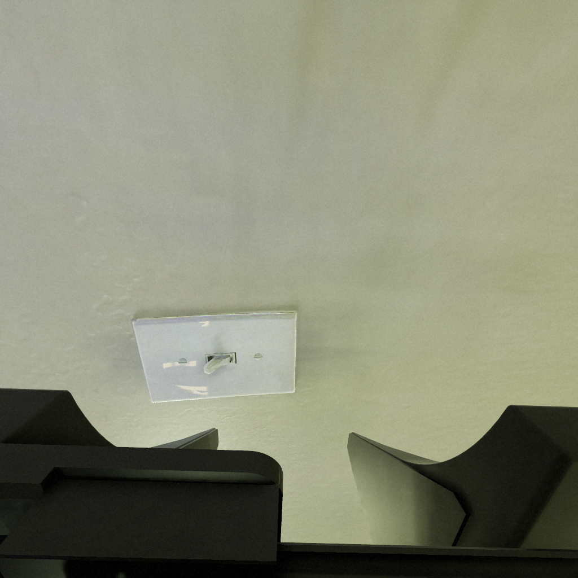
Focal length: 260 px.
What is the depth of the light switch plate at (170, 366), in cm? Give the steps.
True size: about 12.2 cm
Opposite edges: (141, 360), (295, 352)
Size in pixels = sqrt((295 - 141)^2 + (360 - 352)^2) = 154 px
Distance = focal length * true size / size in pixels = 260 * 12.2 / 154 = 20.6 cm
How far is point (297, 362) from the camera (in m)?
0.22
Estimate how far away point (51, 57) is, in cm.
13.5
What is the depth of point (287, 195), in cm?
17.2
